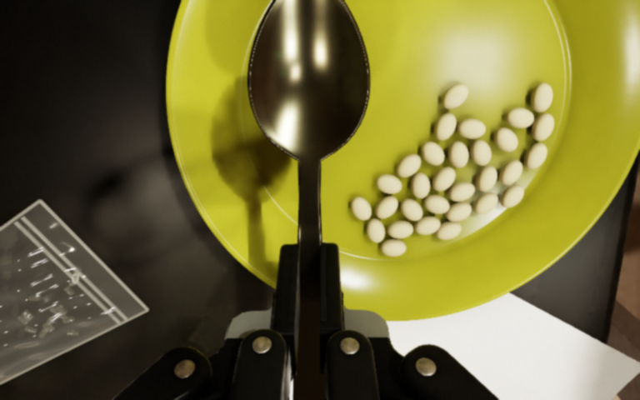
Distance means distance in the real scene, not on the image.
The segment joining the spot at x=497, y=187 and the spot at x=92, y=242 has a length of 8 inches.
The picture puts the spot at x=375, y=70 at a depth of 7 inches.
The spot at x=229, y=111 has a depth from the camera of 7 inches.
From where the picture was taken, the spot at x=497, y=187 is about 8 inches away.
